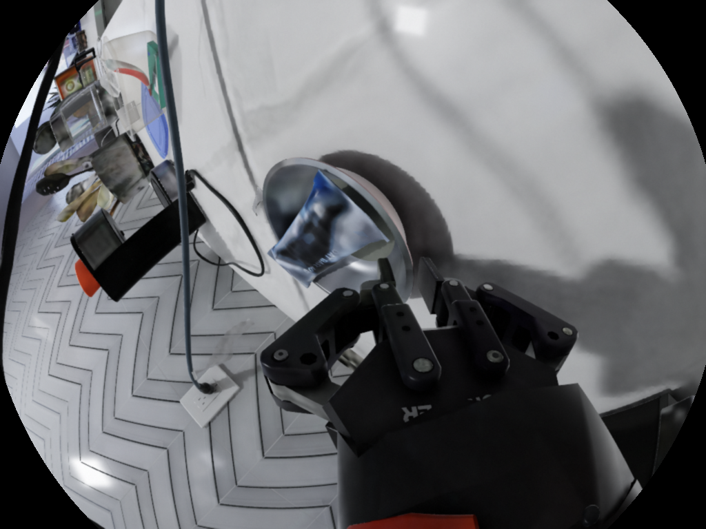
What's the vertical misalignment between the gripper heading and the dark blue-grey cable at (180,176), seen in the wrist cam?
Up: 7.0 cm
Which direction along the image's vertical axis must the gripper shift to point at the spot at (196,164)?
Up
If the end effector travels 2 cm straight along where it's pointed, does it stop short of the dark blue-grey cable at (180,176)? Reply YES or NO.
YES
How far is it, along the gripper's heading, from the fingertips to the spot at (246,224)?
16.8 cm
